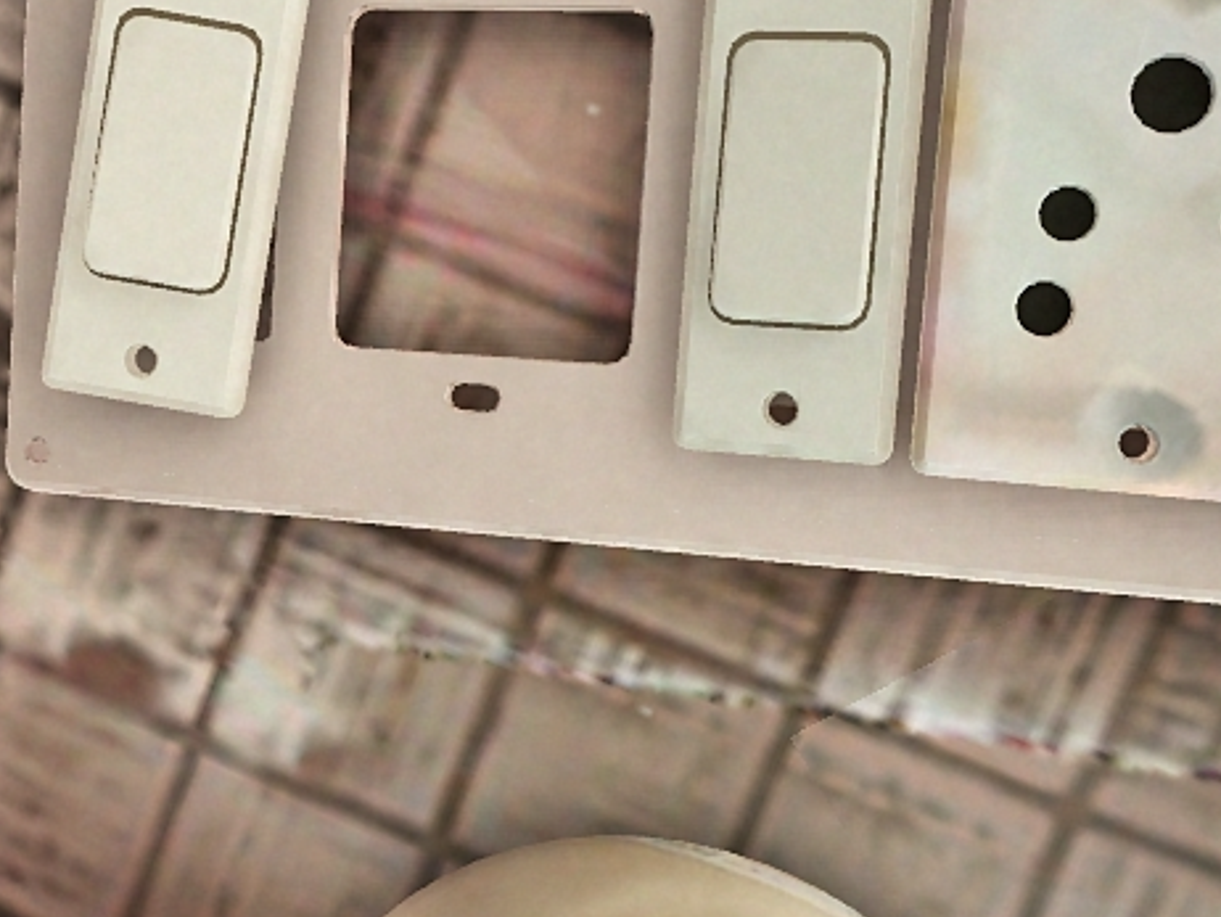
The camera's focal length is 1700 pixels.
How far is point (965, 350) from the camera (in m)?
0.170
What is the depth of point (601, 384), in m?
0.187
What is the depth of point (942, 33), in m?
0.176
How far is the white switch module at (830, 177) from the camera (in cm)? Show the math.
Actual size ~ 2.3 cm
Edge pixels: (692, 166), (914, 185)
Apparent size = sqrt((914 - 692)**2 + (185 - 166)**2) = 223 px
Depth = focal length * actual size / apparent size = 1700 * 2.3 / 223 = 17.5 cm
